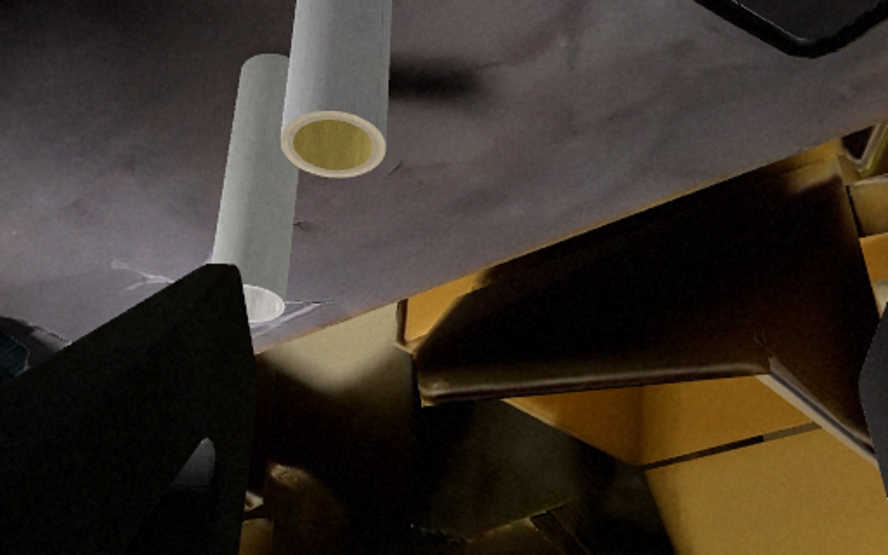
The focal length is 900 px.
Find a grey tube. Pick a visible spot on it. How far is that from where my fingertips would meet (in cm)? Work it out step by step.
Where the fingertips would meet: at (563, 325), depth: about 7.9 cm
Grey tube: at (323, 97), depth: about 24.0 cm
Forward = object depth - fingertip depth = 24.0 - 7.9 = 16.1 cm
Right of the fingertips: about -4.2 cm
Down from the fingertips: about -5.2 cm
Total distance = sqrt(forward^2 + right^2 + down^2) = sqrt(16.1^2 + (-4.2)^2 + (-5.2)^2) = 17.4 cm
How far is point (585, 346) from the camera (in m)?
0.629
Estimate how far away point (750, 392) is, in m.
1.104
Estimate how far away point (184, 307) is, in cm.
6.1
